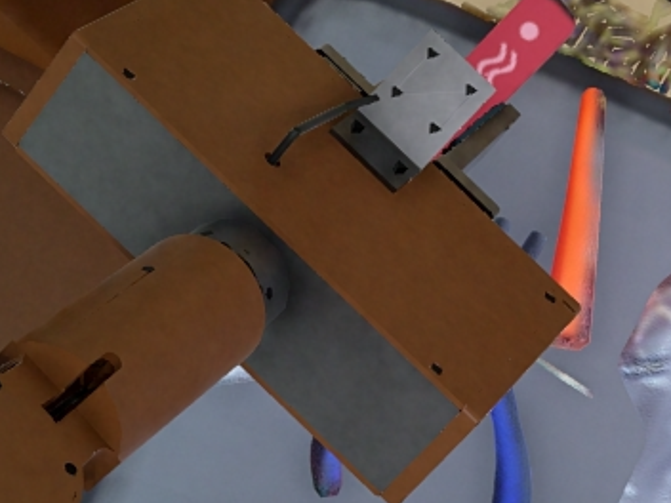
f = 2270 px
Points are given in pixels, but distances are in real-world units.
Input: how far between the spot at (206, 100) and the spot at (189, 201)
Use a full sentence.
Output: The distance from the spot at (206, 100) to the spot at (189, 201) is 3.2 cm.
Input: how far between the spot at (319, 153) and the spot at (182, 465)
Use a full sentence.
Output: The distance from the spot at (319, 153) to the spot at (182, 465) is 21.1 cm.
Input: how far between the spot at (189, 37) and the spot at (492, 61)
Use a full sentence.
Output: The distance from the spot at (189, 37) to the spot at (492, 61) is 15.2 cm.
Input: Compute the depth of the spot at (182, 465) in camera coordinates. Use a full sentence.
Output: The range from the camera to the spot at (182, 465) is 84.7 cm.
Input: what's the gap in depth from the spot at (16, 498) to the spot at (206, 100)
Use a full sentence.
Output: The depth gap between the spot at (16, 498) and the farther spot at (206, 100) is 12.9 cm.
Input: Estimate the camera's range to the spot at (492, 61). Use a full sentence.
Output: The spot at (492, 61) lies at roughly 79.2 cm from the camera.
